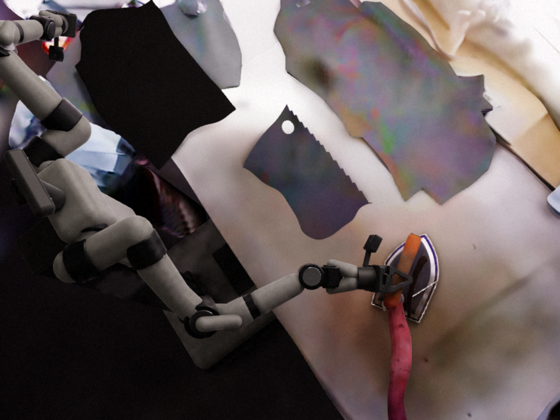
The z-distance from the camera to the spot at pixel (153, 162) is 225 centimeters.
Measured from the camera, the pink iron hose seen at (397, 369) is 181 centimeters away.
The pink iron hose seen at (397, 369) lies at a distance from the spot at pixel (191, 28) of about 121 centimeters.
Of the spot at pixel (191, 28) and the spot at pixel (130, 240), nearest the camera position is the spot at pixel (130, 240).
